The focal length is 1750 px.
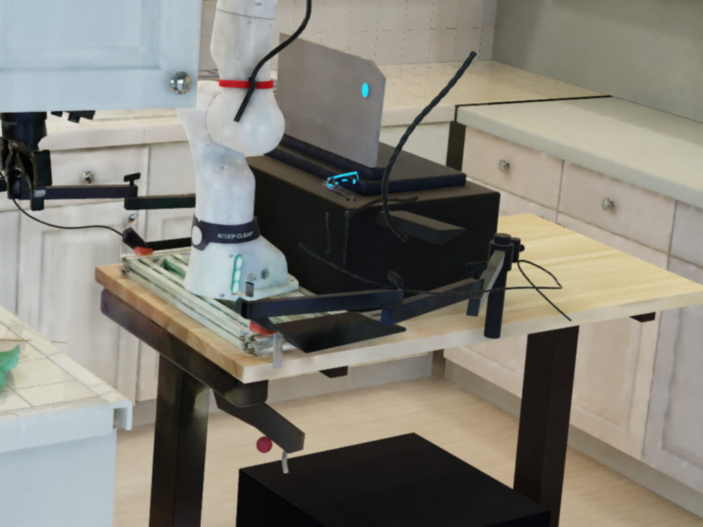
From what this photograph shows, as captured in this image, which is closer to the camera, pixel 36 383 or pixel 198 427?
pixel 36 383

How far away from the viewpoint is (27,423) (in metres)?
2.662

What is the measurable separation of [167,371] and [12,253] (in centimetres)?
132.9

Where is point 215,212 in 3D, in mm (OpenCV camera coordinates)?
(-252, -95, 3247)

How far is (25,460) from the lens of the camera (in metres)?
2.699

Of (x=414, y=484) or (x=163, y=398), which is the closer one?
(x=163, y=398)

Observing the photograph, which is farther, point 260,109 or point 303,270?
point 303,270

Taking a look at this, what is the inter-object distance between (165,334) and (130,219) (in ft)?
4.710

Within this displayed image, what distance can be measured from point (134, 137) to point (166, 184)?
0.179 metres

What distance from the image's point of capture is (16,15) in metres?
2.468

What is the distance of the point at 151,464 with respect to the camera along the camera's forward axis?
4.789m

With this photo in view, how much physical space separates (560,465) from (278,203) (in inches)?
39.13

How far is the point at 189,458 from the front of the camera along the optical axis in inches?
132.97

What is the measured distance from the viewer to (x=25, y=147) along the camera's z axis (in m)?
2.836

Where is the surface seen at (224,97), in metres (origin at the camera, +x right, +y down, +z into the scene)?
(-0.230, -0.301, 3.167)

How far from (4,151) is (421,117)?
2.388 ft

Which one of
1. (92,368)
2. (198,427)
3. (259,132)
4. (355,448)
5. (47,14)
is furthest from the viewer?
(92,368)

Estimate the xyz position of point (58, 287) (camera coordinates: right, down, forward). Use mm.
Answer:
(-782, 63, 4668)

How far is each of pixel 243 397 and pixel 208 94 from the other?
56.8cm

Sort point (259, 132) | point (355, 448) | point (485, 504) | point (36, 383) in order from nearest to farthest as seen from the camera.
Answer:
point (36, 383)
point (259, 132)
point (485, 504)
point (355, 448)

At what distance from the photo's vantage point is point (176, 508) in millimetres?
3394

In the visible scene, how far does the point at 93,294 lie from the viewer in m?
4.736

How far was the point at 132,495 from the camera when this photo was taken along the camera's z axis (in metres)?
4.592
